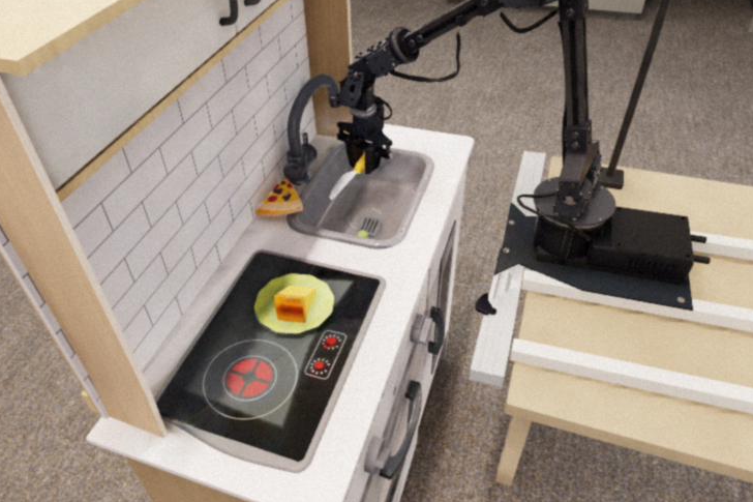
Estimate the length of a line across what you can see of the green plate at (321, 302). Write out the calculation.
Real size ≈ 9.7 cm
Opposite edges: (255, 303), (332, 303)
Size in the image = 332 − 255 = 77 px
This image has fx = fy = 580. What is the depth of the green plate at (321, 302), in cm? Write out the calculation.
Depth = focal length × real size ÷ size in the image = 580 × 9.7 ÷ 77 = 73.1 cm
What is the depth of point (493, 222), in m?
1.69
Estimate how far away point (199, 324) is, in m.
0.73
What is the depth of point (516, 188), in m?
0.92
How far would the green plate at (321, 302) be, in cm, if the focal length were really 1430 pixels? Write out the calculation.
Depth = focal length × real size ÷ size in the image = 1430 × 9.7 ÷ 77 = 180.1 cm
